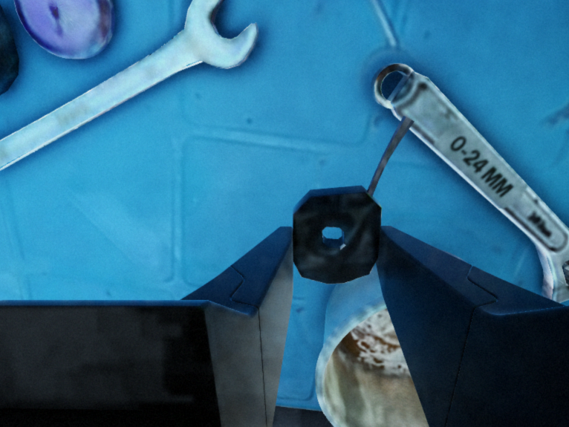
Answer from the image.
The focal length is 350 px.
The camera is separated from the adjustable wrench at (x=446, y=128) by 155 mm.
The distance from the camera to pixel (x=290, y=136) exceeds that to pixel (x=78, y=410) by 129 mm.
Seen from the camera, the combination wrench at (x=119, y=87) lies at a depth of 156 mm.
In this image, the depth of pixel (x=15, y=18) is roughly 153 mm.
The camera's distance to pixel (x=71, y=203) is greater than its distance to pixel (x=439, y=266) by 116 mm.
